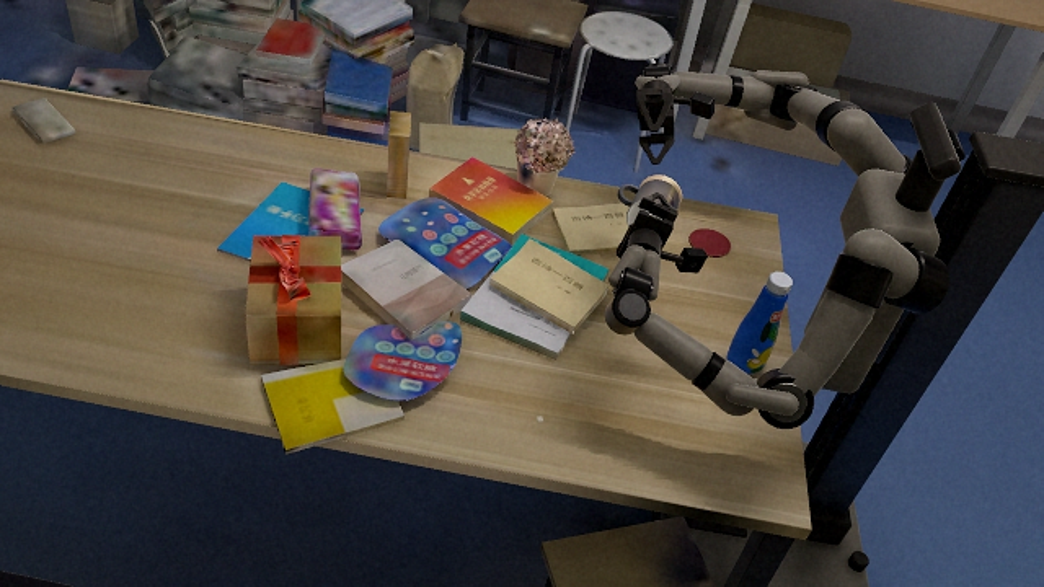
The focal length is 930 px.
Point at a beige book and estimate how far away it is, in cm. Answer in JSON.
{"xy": [568, 295], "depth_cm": 178.1}
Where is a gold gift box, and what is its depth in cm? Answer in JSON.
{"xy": [309, 333], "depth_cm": 157.6}
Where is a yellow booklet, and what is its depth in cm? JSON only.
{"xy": [325, 398], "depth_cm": 156.4}
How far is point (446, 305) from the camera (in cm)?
173.8
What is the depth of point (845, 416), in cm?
189.5
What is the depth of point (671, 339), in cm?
147.9
